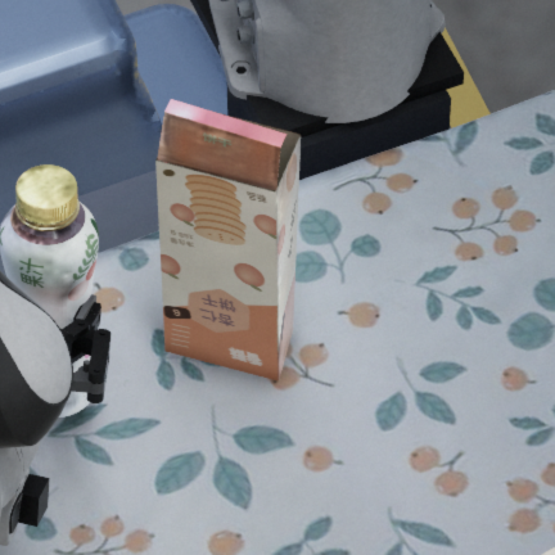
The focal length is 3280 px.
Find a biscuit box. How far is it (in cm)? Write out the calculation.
Pixel: (221, 305)
Edges: (159, 237), (296, 242)
Span in pixels = √((296 − 159)² + (242 − 237)²) = 137 px
Physical span ≈ 10.2 cm
Depth = focal length × physical span ÷ span in pixels = 3280 × 10.2 ÷ 137 = 244.2 cm
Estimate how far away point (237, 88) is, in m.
2.65
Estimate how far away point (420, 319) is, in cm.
252.4
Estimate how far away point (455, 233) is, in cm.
257.1
